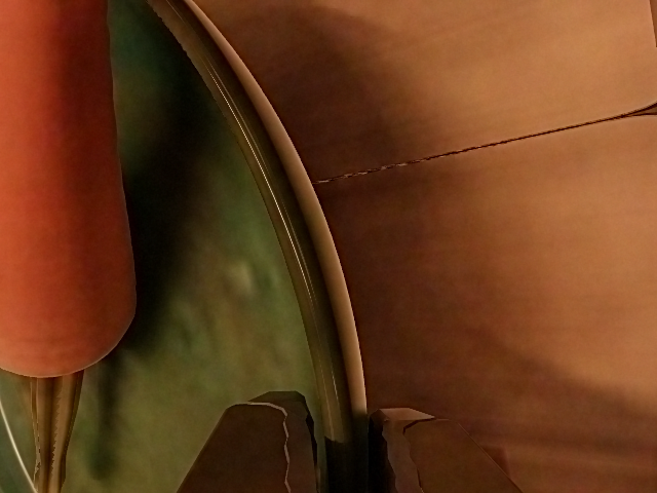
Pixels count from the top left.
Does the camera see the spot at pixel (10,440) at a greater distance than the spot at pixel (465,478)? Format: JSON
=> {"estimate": true}
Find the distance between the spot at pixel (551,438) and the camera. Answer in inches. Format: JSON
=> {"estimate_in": 6.0}
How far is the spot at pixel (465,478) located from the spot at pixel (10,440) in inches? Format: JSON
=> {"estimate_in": 7.5}
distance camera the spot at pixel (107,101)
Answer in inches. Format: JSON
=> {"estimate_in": 4.7}
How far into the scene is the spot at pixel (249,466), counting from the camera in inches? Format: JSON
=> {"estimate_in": 3.5}
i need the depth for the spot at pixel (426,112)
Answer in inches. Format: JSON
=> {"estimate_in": 6.1}
